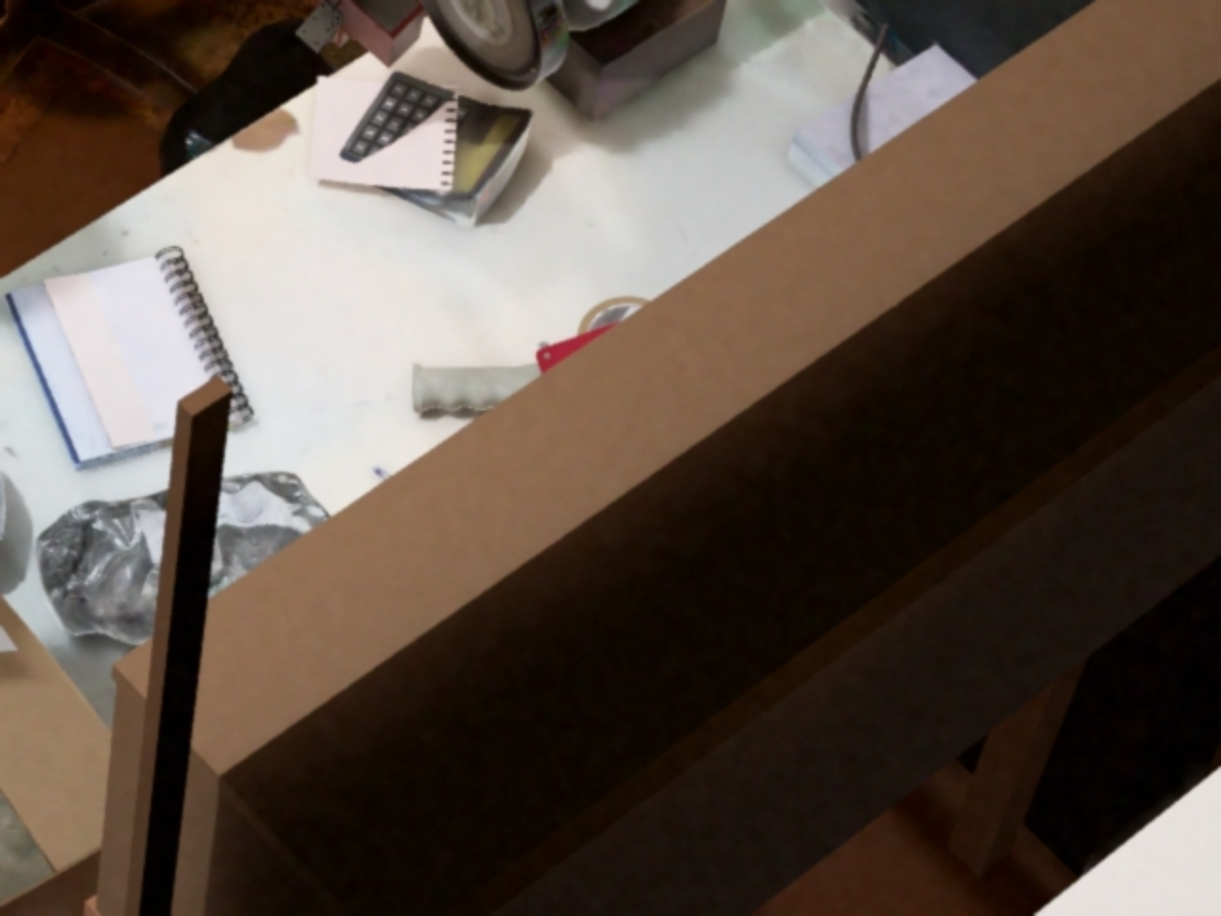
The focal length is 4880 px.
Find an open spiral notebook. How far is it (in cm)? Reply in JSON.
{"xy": [151, 336], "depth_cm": 440.4}
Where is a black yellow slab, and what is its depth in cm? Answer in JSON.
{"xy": [489, 130], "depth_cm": 456.6}
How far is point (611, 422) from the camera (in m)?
3.551
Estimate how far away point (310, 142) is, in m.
4.576
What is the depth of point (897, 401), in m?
3.596
